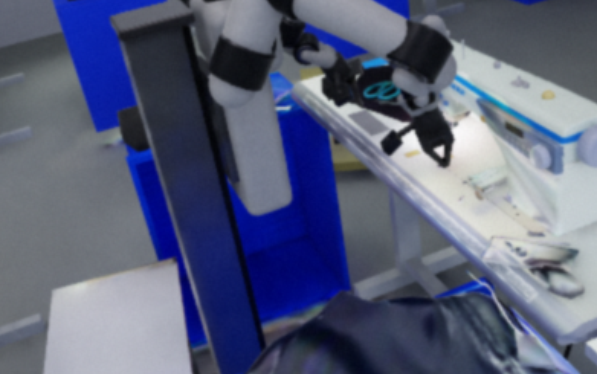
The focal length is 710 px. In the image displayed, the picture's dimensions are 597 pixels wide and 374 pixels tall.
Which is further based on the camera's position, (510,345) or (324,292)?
(324,292)

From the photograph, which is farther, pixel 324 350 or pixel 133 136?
pixel 133 136

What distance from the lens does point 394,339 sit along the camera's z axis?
3.708ft

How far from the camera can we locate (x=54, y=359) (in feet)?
5.277

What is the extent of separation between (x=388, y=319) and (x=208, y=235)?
15.86 inches

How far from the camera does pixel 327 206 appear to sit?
7.503 ft

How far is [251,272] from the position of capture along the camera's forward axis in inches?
99.41

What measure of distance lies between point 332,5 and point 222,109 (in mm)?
324

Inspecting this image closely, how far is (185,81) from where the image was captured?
1215 millimetres

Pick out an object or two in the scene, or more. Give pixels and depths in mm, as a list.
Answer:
- white sewing machine [568, 185]: 1237 mm
- sewing machine handwheel [588, 150]: 1167 mm

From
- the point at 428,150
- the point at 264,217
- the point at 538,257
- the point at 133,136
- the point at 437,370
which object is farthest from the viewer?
the point at 264,217

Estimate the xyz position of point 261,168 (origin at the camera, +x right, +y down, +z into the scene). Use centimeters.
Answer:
(-6.8, -3.4, 131.0)

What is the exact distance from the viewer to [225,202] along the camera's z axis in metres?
1.363

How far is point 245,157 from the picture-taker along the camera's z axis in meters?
1.289

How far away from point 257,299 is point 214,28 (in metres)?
1.398

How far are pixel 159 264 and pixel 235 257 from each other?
50.6 cm

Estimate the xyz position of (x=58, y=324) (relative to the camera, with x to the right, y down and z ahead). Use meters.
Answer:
(-0.580, 0.332, 1.713)

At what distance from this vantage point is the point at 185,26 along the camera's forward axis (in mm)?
1183
